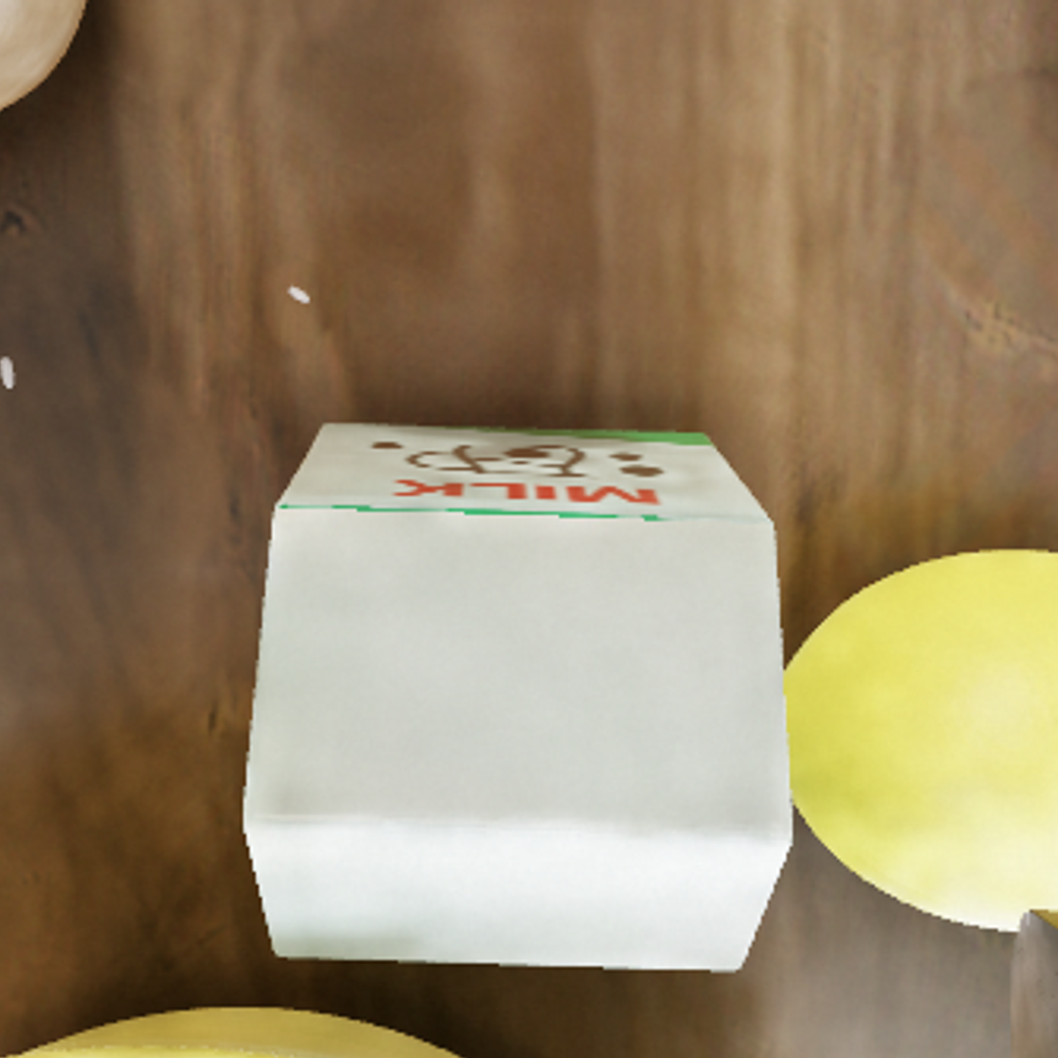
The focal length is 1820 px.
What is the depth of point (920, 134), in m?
0.228
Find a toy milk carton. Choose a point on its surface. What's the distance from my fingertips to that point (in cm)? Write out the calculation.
Where the fingertips would meet: at (408, 1026), depth ~ 12.1 cm
Toy milk carton: at (595, 712), depth ~ 17.3 cm
Forward = object depth - fingertip depth = 17.3 - 12.1 = 5.2 cm
Right of the fingertips ~ 1.5 cm
Down from the fingertips ~ -1.7 cm
Total distance = sqrt(forward**2 + right**2 + down**2) = sqrt(5.2**2 + 1.5**2 + (-1.7)**2) = 5.7 cm
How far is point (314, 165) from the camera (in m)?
0.229
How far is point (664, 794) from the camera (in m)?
0.170
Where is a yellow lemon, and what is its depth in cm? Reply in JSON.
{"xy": [1024, 740], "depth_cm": 20.1}
